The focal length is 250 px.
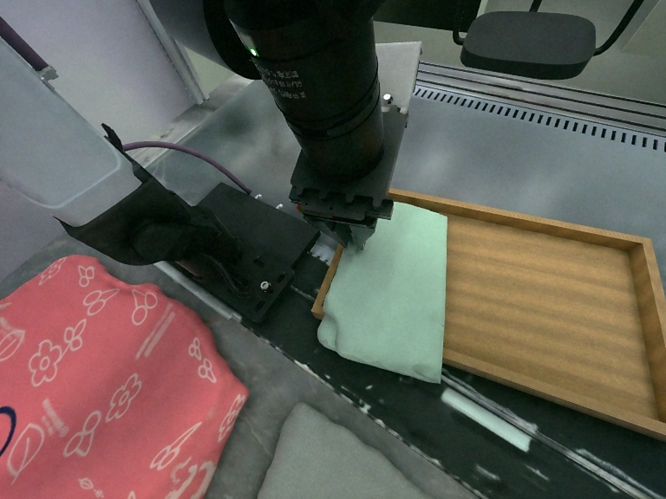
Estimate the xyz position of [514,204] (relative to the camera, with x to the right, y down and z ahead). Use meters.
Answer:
(0.231, -0.057, 0.323)

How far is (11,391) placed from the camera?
0.851ft

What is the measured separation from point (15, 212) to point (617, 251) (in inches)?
31.67

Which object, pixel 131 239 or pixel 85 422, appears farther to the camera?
pixel 85 422

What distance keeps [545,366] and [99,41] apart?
2.350 ft

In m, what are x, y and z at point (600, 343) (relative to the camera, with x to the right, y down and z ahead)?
(0.242, 0.085, 0.230)

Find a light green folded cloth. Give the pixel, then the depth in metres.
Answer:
(379, 292), 0.243 metres

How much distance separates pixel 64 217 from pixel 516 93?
608 millimetres

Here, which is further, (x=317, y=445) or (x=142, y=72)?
(x=142, y=72)

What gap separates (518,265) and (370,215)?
0.198 meters

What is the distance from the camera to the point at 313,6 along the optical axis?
0.283 ft

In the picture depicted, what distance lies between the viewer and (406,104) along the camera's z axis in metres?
0.192

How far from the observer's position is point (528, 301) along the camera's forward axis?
25.4cm

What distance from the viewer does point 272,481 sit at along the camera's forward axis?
194mm

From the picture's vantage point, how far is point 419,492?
0.200 m

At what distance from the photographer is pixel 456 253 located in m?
0.289

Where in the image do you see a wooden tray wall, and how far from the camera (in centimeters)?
(595, 236), 26.7 centimeters

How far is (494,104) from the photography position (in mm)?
431

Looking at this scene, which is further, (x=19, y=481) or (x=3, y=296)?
(x=3, y=296)
